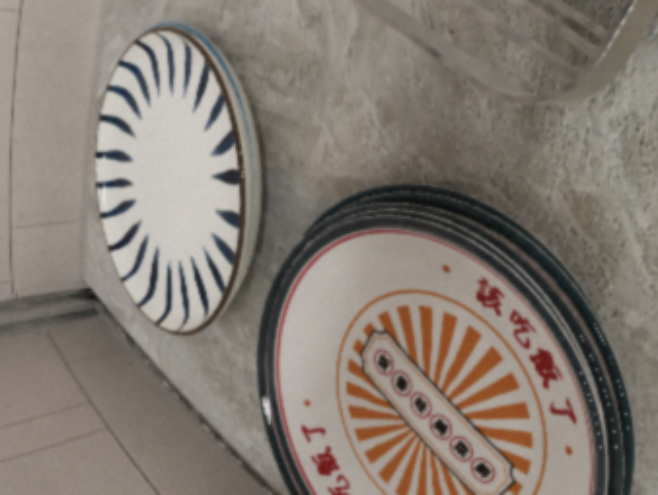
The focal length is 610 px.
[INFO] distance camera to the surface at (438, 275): 23.1 cm
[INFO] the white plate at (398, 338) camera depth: 25.6 cm
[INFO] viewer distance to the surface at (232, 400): 42.2 cm
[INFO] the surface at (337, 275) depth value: 27.0 cm
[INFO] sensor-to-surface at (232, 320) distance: 40.5 cm
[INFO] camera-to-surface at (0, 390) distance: 50.0 cm
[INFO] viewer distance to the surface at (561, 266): 20.6 cm
